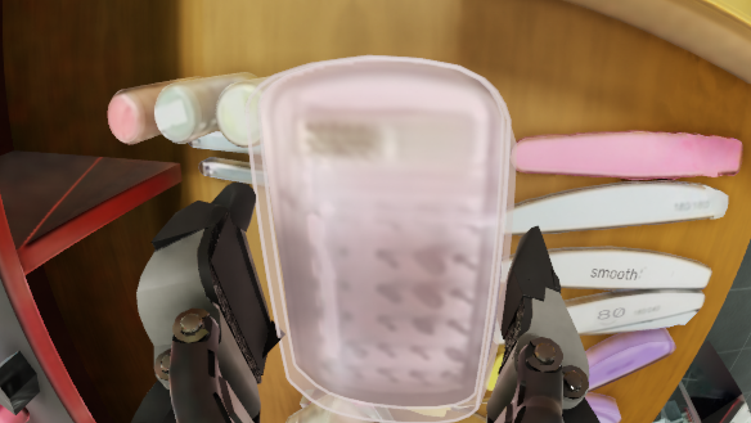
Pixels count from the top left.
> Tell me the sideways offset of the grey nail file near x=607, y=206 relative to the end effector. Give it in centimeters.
Right by 14.5 cm
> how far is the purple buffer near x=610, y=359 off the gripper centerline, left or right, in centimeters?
Right by 17.8 cm
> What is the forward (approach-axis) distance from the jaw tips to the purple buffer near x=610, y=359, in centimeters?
3.4 cm
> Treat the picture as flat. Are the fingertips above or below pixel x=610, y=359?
Above
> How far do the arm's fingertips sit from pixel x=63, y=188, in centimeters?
24.8 cm
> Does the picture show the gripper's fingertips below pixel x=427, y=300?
No
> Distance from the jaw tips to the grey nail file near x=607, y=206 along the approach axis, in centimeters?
8.9 cm
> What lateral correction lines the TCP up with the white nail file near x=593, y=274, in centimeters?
Right by 14.8 cm
